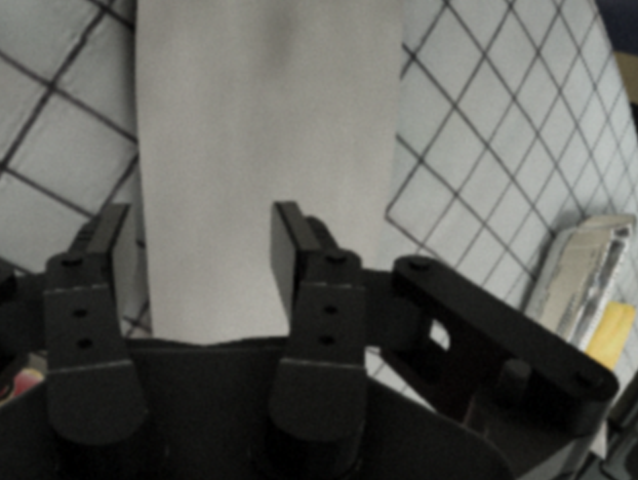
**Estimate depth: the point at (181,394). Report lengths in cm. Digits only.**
7.3

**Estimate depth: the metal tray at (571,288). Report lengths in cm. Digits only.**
50.0

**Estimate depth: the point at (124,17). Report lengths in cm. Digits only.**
17.5

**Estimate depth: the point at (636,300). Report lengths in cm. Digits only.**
69.9

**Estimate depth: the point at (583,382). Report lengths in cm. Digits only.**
7.7

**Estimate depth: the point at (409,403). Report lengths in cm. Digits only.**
7.6

